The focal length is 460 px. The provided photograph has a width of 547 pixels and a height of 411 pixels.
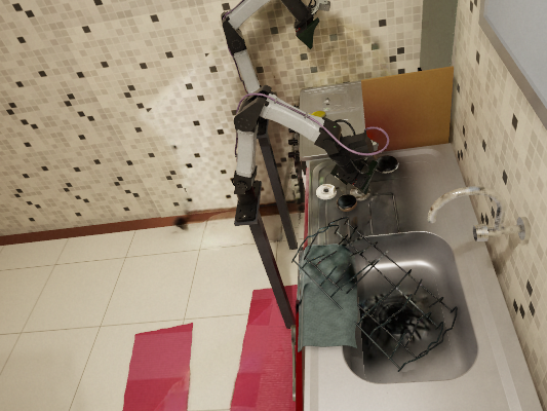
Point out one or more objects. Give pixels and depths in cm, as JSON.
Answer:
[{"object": "small pink mat", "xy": [159, 357], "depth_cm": 224.4}]

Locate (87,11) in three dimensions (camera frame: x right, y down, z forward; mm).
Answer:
(-799, -835, 2007)

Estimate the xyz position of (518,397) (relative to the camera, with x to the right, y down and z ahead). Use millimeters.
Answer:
(545, 425, 988)

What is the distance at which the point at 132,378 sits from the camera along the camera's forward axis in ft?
7.19

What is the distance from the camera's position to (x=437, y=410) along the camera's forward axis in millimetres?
1015

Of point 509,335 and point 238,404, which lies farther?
point 238,404

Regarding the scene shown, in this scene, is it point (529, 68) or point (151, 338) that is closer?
point (529, 68)

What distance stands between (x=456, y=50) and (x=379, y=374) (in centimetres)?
105.7

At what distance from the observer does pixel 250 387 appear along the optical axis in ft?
6.65

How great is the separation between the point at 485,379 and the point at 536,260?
30.0 centimetres

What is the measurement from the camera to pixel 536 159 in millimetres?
926

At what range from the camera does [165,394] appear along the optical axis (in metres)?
2.10

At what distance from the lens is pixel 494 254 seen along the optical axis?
131.6 centimetres

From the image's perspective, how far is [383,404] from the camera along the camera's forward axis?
1.05 m

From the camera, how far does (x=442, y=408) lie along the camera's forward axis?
101.6cm

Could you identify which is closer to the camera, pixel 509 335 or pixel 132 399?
pixel 509 335

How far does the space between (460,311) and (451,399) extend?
292 mm

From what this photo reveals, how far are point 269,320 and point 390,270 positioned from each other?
3.114ft
